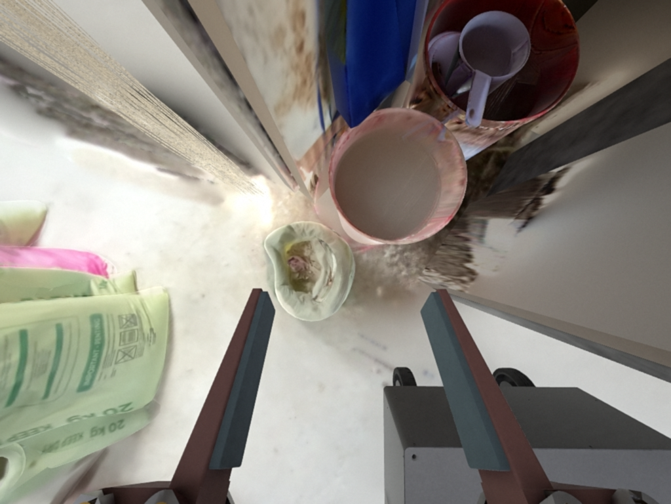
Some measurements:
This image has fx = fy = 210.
Query: What depth does the camera see the lilac plastic scoop at (476, 58) at in m? Round it. Reply in plain English.
Result: The depth is 0.43 meters.
Query: Depth to the pinkish-white bucket at (419, 176), please. In m, please. Round it. Reply in plain English.
Result: Its depth is about 0.53 meters.
Query: Pixel (549, 490) closer than pixel (572, 400)? (yes/no)
Result: yes
Query: Which object lies further away from the lens, pixel (542, 2) or pixel (28, 360)? Reply in plain English.
Result: The farther one is pixel (28, 360).
Query: Is it the case that pixel (42, 231) lies farther from the camera than pixel (542, 409)? (yes/no)
Result: yes
Query: What's the z-distance of pixel (95, 314) from the camera in m? Round it. Reply in plain English.
Result: About 0.63 meters.
Query: The lilac plastic scoop at (476, 58) and the pinkish-white bucket at (419, 176): distance in m? Round it. Reply in plain English.
Result: It's about 0.24 meters.
